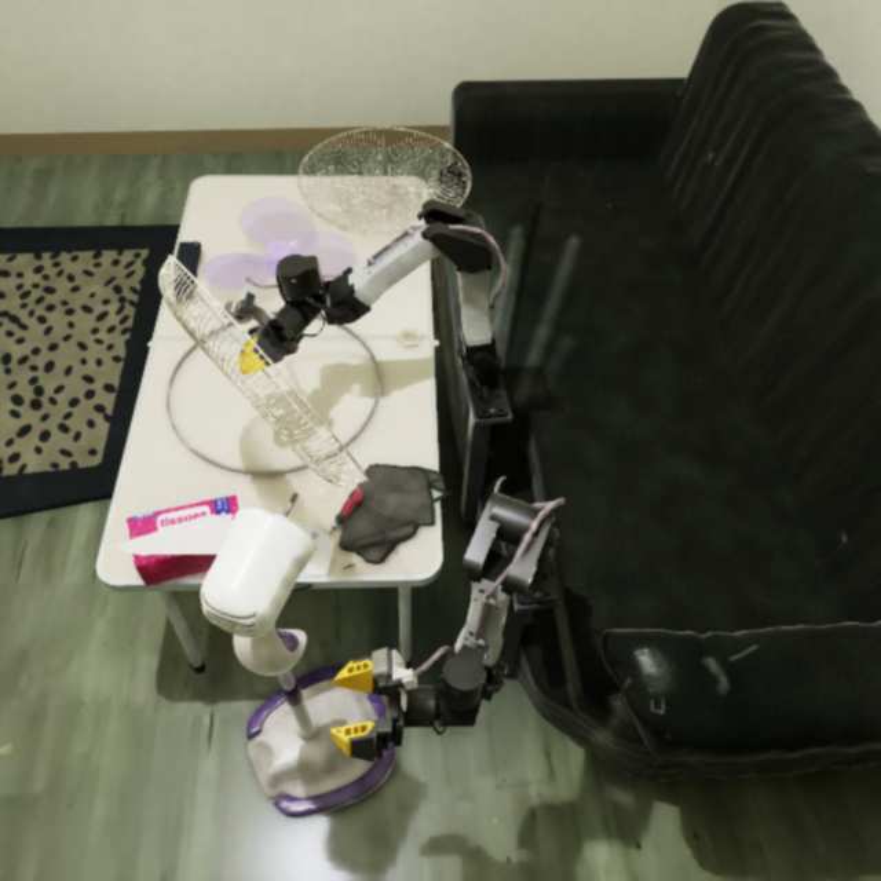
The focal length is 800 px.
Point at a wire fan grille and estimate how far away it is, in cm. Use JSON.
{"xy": [391, 194], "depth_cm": 208.9}
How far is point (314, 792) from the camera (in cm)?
170.2
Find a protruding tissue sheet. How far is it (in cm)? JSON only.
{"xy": [216, 532], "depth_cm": 137.1}
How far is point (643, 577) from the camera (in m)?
1.623
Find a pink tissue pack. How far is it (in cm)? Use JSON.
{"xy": [153, 518], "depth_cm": 140.8}
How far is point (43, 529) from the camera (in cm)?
209.6
